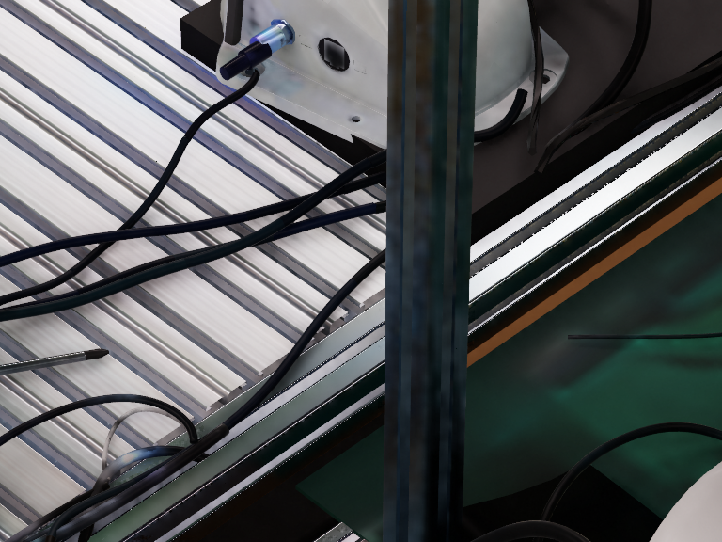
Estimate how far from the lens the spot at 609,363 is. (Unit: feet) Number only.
7.3

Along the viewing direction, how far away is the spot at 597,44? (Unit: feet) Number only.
7.7

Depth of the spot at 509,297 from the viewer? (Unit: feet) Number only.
7.4

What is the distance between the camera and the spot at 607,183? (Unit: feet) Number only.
7.6

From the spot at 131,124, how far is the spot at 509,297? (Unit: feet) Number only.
0.8

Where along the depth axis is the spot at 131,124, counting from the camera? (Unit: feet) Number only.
7.6

